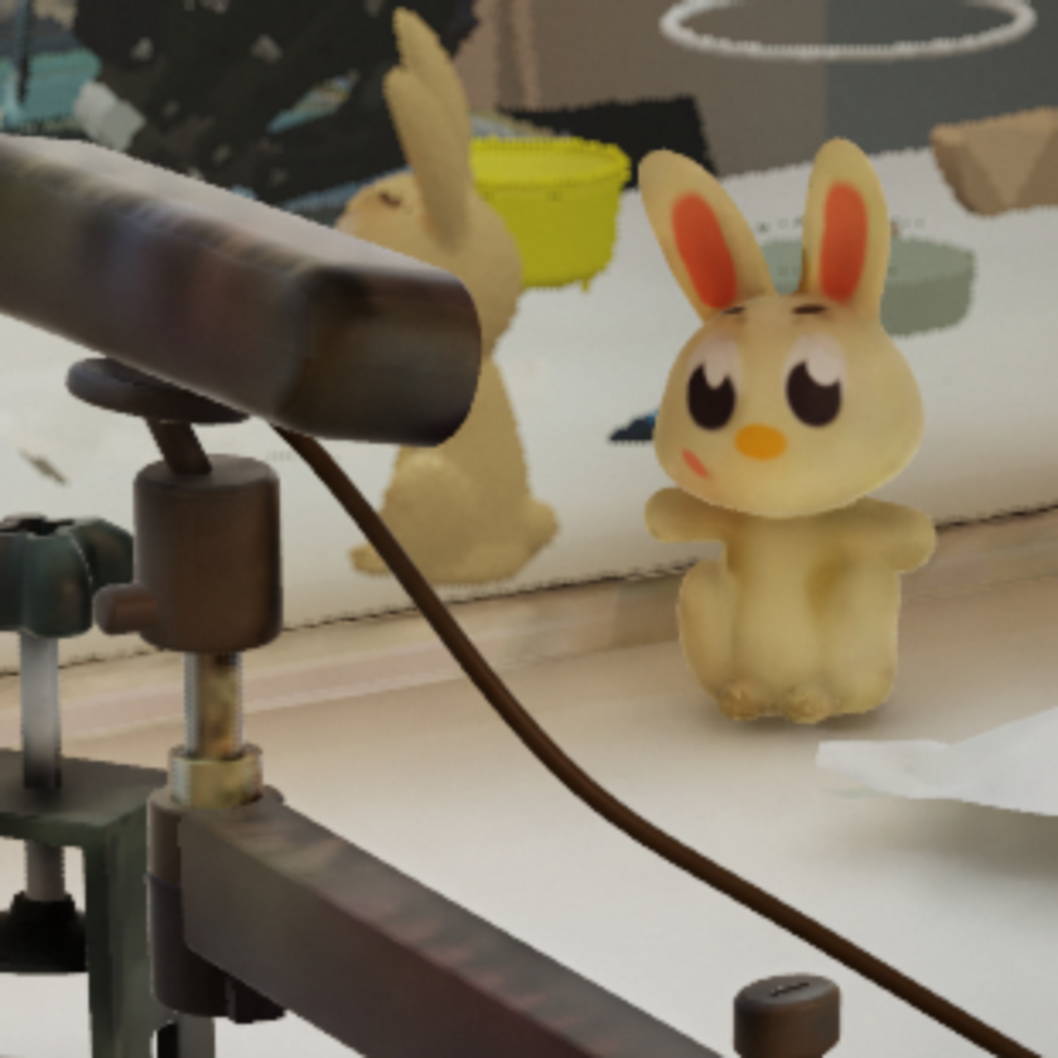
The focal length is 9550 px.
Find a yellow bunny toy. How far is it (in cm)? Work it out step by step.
Pixel: (790, 479)
Opposite edges: (652, 442), (924, 422)
Size in the image = √((924 - 652)² + (442 - 422)²) = 273 px
Physical size ≈ 6.3 cm
Depth = focal length × physical size / size in the image = 9550 × 6.3 / 273 = 220.4 cm
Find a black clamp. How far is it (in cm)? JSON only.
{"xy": [1, 575], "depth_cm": 190.3}
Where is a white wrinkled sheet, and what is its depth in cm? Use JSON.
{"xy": [1028, 762], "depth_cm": 209.1}
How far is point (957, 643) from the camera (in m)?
2.293
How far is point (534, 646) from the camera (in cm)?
228.8
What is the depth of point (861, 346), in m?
2.196
